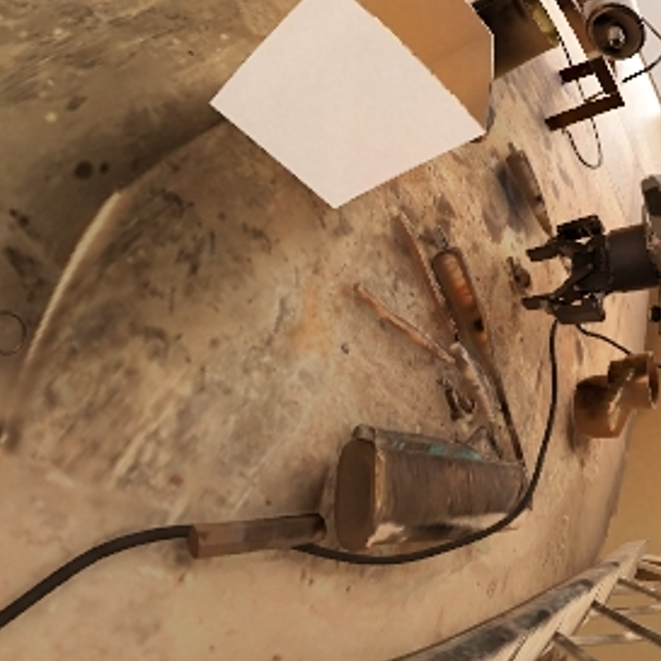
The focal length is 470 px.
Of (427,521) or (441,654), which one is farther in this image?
(427,521)

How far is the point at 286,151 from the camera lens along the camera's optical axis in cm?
33.1

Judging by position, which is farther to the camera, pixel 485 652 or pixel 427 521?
pixel 427 521

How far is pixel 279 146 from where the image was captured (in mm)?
329

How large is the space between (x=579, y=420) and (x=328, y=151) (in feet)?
1.823

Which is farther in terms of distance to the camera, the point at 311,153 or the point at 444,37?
the point at 444,37

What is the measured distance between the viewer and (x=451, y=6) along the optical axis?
33.3 centimetres

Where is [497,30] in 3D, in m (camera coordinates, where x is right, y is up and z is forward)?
(0.206, 0.386, 0.487)

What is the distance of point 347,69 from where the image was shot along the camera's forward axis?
25.2 centimetres

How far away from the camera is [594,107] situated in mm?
689

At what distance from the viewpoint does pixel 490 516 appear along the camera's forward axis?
38.8 centimetres

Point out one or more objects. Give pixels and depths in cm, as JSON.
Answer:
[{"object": "open cardboard box", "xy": [398, 81], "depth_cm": 25.1}, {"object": "short brown rod", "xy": [219, 545], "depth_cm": 24.8}]

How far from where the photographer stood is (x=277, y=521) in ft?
0.922

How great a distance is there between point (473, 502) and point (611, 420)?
0.361 meters

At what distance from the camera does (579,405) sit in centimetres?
62.9

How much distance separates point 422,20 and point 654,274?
0.347 m

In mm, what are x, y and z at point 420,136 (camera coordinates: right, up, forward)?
(57, 128, 286)

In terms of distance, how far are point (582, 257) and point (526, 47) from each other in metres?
0.286
